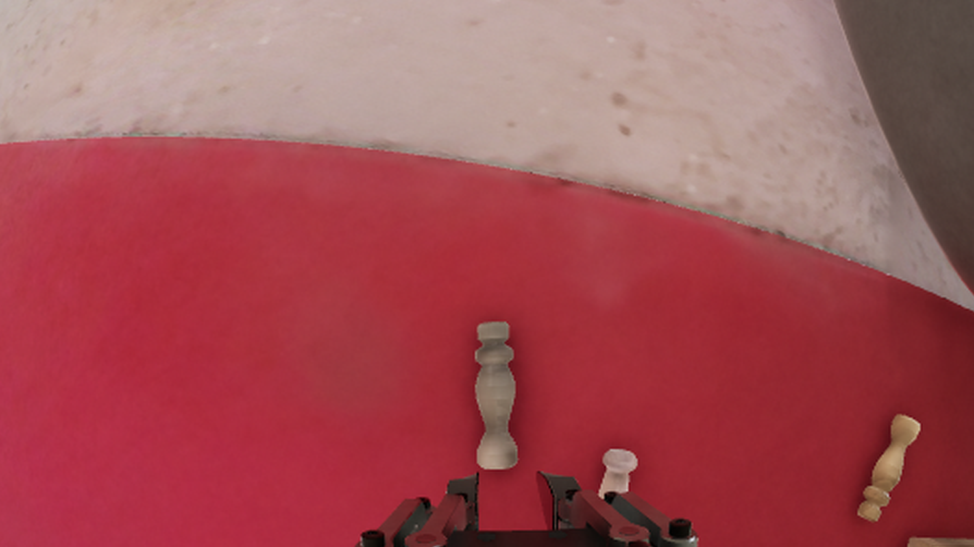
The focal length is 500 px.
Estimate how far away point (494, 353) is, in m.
0.247
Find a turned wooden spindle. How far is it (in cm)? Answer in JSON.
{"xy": [494, 396], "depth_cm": 24.6}
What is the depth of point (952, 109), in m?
0.154
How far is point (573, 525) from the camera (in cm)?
15.2
